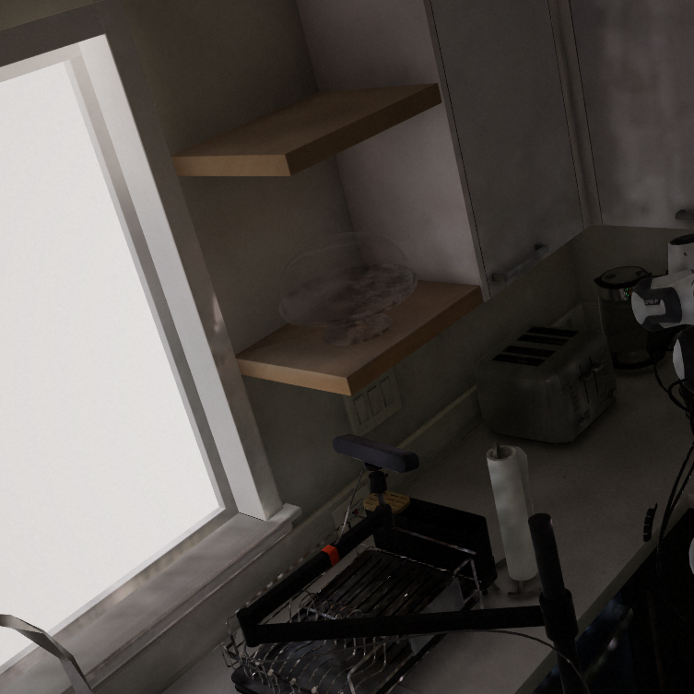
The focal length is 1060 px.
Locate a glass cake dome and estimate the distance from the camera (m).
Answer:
[333, 278], 1.955 m

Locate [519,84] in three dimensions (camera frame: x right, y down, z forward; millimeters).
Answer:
(357, -544, 2188)

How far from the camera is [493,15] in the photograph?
210.3 centimetres

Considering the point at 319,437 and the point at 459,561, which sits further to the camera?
the point at 319,437

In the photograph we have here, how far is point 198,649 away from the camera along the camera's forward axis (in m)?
2.14

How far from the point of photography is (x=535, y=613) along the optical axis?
4.573ft

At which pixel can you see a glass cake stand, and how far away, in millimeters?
(375,323), 2107 millimeters

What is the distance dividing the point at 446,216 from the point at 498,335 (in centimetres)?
70.6

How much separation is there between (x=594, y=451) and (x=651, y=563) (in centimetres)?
37.0

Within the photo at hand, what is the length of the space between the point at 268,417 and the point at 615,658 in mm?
869

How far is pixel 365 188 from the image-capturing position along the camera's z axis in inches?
89.51

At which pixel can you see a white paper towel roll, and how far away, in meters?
[519, 567], 2.086 meters

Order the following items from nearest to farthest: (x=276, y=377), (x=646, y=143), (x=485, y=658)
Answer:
(x=485, y=658)
(x=276, y=377)
(x=646, y=143)

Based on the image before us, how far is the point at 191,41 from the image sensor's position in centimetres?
199.4

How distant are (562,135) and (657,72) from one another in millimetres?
250

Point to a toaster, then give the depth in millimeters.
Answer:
(553, 381), 2471 millimeters

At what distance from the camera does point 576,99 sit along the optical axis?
2.33m

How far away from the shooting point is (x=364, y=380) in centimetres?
195.5

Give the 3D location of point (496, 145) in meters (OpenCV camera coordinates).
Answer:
(0.305, -0.412, 2.154)

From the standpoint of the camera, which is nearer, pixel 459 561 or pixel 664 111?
pixel 459 561

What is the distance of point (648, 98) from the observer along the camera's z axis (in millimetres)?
2199
